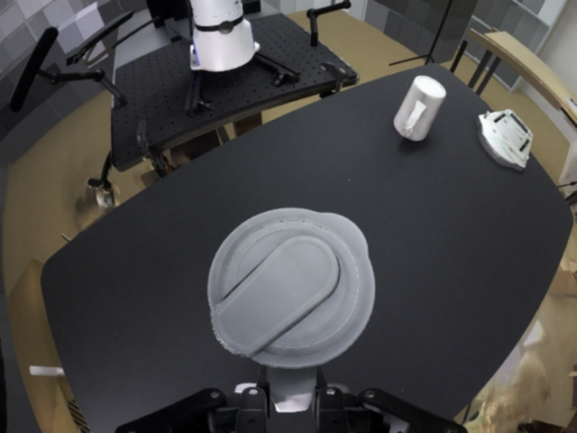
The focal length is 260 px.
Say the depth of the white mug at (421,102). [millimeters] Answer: 421 mm.
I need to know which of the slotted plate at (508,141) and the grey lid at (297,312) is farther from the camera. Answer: The slotted plate.
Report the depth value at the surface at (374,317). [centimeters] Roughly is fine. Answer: 37 cm.
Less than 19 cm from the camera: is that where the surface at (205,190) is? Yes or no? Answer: No.
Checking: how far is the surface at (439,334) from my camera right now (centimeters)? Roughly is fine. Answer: 35 cm.
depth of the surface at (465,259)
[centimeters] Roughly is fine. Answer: 40 cm.
